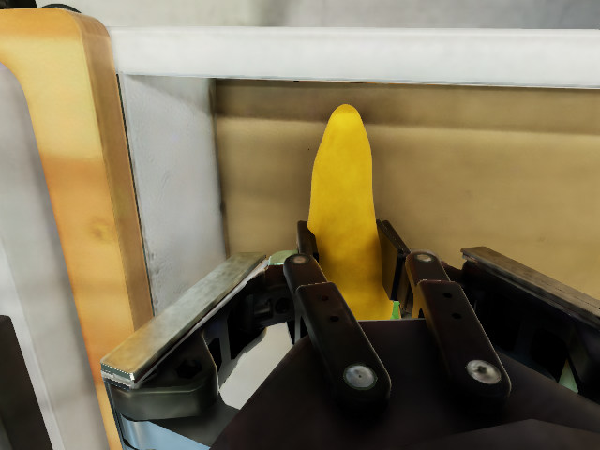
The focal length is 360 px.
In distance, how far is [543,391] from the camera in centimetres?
7.7

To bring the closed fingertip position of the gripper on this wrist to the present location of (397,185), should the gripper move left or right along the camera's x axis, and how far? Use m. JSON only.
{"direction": "right", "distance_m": 0.028}

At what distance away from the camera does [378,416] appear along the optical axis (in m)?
0.07

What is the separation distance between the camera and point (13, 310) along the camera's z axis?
0.11 meters

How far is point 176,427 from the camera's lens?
75 mm

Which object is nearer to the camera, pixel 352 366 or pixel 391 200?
pixel 352 366

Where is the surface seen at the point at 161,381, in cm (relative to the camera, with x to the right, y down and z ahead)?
(-2.9, 3.3, 7.6)

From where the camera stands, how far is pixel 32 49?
3.79 inches

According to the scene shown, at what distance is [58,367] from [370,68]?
142 mm

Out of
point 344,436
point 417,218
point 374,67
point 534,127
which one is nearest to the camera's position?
point 344,436

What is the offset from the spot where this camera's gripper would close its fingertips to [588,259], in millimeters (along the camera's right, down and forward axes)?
(126, 11, 9)

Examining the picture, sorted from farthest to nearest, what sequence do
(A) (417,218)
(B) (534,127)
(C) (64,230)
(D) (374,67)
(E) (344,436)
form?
(A) (417,218)
(B) (534,127)
(C) (64,230)
(D) (374,67)
(E) (344,436)

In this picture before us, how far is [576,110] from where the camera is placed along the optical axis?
5.94 inches

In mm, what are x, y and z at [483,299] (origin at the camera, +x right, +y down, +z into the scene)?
(62, 25, 120)

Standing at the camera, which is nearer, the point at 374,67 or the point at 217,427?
the point at 217,427

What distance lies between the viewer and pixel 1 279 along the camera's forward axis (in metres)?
0.11

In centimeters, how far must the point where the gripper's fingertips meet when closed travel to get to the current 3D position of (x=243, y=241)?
6.2

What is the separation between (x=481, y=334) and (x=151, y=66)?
0.12 meters

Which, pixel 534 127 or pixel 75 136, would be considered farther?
pixel 534 127

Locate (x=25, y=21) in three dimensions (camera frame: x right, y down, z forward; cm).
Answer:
(-7.2, -5.4, 9.4)

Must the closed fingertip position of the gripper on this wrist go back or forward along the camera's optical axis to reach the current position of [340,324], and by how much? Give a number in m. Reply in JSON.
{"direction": "back", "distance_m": 0.086}

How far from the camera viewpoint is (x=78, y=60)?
0.313ft

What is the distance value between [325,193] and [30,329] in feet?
0.36

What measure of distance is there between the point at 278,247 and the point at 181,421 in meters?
0.13

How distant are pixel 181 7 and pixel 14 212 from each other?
0.64 meters

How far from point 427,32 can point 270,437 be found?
9.9 cm

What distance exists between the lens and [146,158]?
12.3 cm
